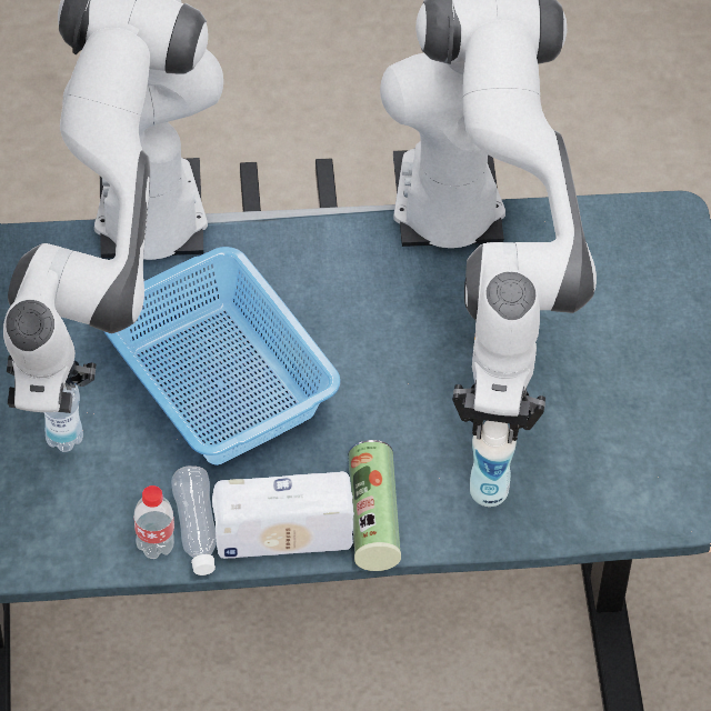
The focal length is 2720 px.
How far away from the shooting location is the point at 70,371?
3.995 m

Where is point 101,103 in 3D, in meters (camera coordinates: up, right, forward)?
(0.353, -0.357, 3.827)

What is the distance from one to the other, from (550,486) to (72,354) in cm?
80.9

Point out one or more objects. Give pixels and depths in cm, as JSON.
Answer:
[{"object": "clear soda bottle", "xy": [161, 534], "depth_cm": 410.4}, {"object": "white tissue pack", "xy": [242, 530], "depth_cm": 410.2}, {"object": "yogurt bottle", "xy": [486, 489], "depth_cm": 408.1}, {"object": "blue basket", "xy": [224, 266], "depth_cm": 440.8}, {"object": "green chips can", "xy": [367, 471], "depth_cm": 418.5}]

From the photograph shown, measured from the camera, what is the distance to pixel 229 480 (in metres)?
4.125

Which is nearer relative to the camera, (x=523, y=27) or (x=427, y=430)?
(x=523, y=27)

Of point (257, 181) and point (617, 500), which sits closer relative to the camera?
point (617, 500)

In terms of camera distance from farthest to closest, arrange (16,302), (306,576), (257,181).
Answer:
(257,181) → (306,576) → (16,302)

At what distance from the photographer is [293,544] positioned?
4.150 meters

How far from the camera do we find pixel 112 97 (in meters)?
3.829

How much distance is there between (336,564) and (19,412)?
57.5 centimetres

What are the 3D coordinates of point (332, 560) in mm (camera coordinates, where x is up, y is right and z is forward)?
(-314, -35, 4168)

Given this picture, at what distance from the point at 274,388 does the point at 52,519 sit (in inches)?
16.62

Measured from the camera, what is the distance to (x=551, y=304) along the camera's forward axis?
3829mm

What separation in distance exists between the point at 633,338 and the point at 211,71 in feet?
2.675

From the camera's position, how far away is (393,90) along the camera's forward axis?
4251 millimetres

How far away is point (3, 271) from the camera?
14.736 ft

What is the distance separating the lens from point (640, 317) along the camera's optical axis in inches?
175.75
